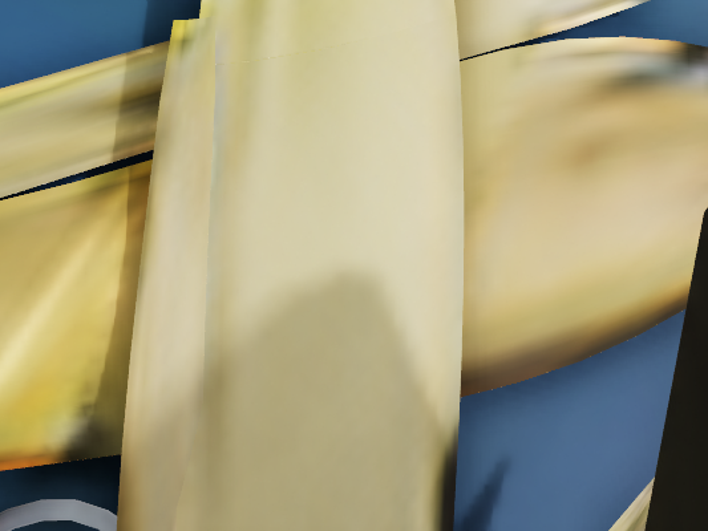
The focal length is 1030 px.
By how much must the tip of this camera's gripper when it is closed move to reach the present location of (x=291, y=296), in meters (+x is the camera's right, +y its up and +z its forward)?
(-0.004, 0.004, 0.032)

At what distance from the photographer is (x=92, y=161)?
0.111m

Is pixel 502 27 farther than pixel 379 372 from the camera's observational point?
Yes

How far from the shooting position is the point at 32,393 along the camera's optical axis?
9.9 cm

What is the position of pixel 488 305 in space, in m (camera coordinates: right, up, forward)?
(0.014, -0.004, 0.106)

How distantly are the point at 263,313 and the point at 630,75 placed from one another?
0.161 feet

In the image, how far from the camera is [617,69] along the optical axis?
114 mm

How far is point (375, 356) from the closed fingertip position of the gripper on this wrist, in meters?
0.031

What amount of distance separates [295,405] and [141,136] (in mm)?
37

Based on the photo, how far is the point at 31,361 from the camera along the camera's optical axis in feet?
0.326

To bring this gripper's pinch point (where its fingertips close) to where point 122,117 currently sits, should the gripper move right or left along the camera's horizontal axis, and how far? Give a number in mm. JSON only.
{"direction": "left", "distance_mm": 23}

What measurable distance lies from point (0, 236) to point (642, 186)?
66 millimetres

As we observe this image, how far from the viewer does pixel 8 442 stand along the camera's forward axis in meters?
0.100

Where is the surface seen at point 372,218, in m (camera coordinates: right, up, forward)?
(0.002, 0.005, 0.101)

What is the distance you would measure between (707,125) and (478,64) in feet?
0.083

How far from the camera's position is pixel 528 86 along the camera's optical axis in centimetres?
11.3

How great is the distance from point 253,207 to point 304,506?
29 millimetres

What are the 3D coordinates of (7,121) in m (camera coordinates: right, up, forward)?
(-0.038, 0.016, 0.112)

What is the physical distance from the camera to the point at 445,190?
0.103 m

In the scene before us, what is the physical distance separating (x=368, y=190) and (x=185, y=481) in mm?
33

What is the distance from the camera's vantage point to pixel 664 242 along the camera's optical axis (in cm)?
10.8

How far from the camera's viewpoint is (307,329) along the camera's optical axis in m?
0.097
